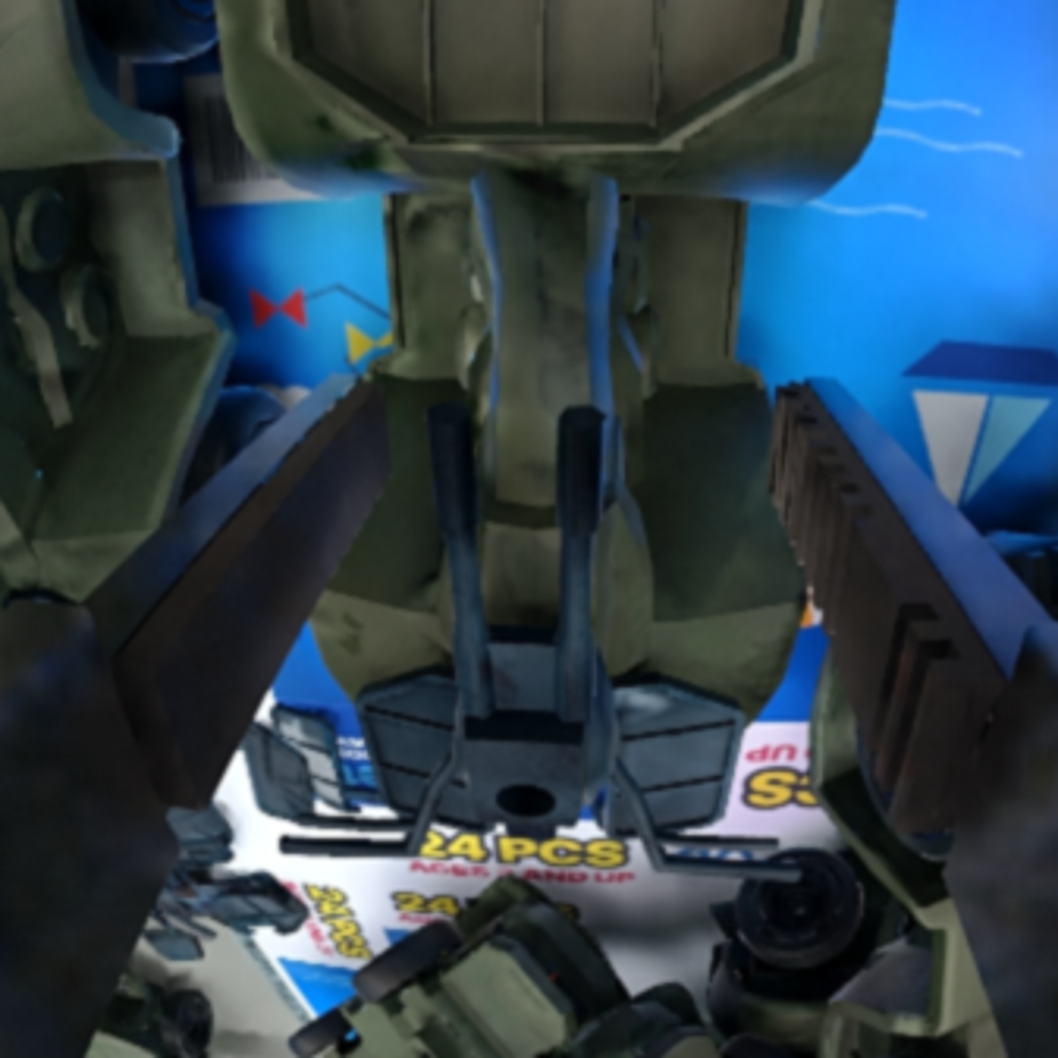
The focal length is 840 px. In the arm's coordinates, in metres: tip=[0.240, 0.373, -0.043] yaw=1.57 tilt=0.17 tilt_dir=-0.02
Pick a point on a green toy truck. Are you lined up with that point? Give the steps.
Green toy truck: at (469, 977)
Going straight down, the gripper lands at: (585, 370)
Gap right in the picture ≈ -0.042 m
Gap up in the picture ≈ -0.231 m
Picture right, in the arm's axes = (cos(yaw), sin(yaw)) = (cos(1.57), sin(1.57)) = (0.001, 1.000)
Picture up, in the arm's axes = (-sin(yaw), cos(yaw)) = (-1.000, 0.001)
Move = gap right * picture right + gap up * picture up = -0.042 * (0.001, 1.000) + (-0.231) * (-1.000, 0.001) = (0.231, -0.042) m
Goal = tip + move = (0.240, 0.373) + (0.231, -0.042) = (0.471, 0.331) m
Distance to move = sqrt(0.231^2 + (-0.042)^2) = 0.235 m
Lined up (within 0.02 m)? 0.235 >= 0.02, so no
